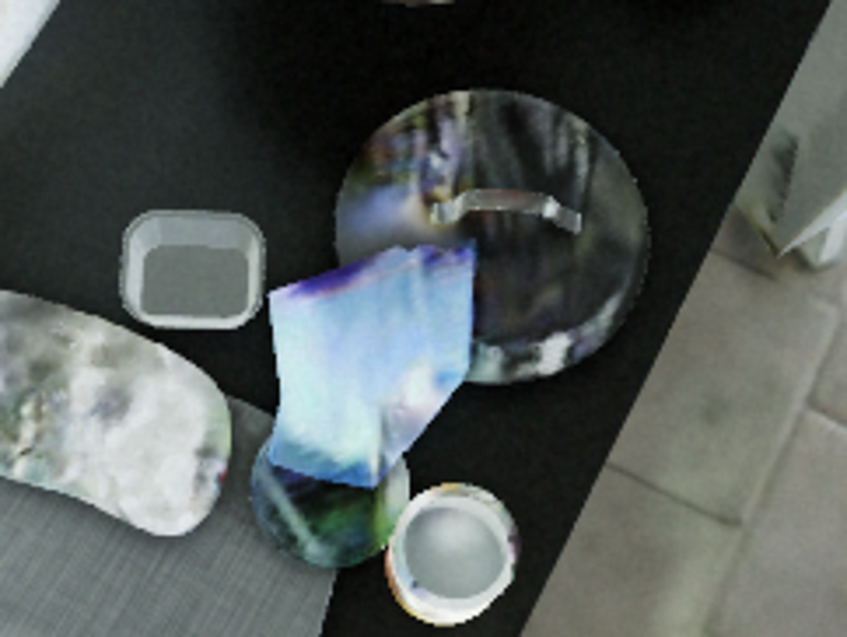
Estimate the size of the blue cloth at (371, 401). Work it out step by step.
Physical span ≈ 16.0 cm
Edges: (371, 256), (371, 486)
Span in the image = 486 - 256 = 230 px
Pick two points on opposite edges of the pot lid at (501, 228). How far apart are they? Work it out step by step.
Physical span ≈ 21.5 cm
Edges: (389, 122), (611, 332)
Span in the image = √((611 - 389)² + (332 - 122)²) = 306 px
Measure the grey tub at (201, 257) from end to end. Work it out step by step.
Physical span ≈ 9.4 cm
Edges: (122, 269), (261, 269)
Span in the image = 261 - 122 = 139 px
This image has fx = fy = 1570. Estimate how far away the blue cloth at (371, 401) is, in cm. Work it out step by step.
Distance from the camera = focal length × physical span / span in the image = 1570 × 16.0 / 230 = 109.2 cm
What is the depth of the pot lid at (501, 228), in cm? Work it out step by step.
Distance from the camera = focal length × physical span / span in the image = 1570 × 21.5 / 306 = 110.3 cm
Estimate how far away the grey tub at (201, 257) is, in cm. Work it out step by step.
Distance from the camera = focal length × physical span / span in the image = 1570 × 9.4 / 139 = 106.2 cm
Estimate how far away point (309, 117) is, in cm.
113.3
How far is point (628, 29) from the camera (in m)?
1.16
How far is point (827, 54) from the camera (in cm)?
160.4
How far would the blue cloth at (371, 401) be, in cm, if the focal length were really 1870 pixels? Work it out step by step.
Distance from the camera = focal length × physical span / span in the image = 1870 × 16.0 / 230 = 130.1 cm
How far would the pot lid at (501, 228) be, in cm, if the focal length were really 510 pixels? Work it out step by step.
Distance from the camera = focal length × physical span / span in the image = 510 × 21.5 / 306 = 35.8 cm
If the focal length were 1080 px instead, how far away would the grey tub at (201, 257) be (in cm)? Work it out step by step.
Distance from the camera = focal length × physical span / span in the image = 1080 × 9.4 / 139 = 73.0 cm
